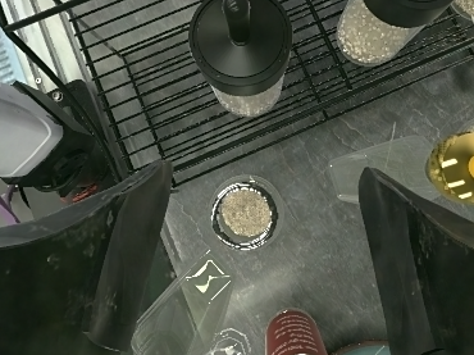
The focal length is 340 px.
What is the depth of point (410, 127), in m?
0.447
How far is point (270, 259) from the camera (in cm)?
42.6
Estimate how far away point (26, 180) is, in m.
0.282
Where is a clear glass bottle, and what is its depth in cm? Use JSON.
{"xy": [195, 309], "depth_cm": 25.6}
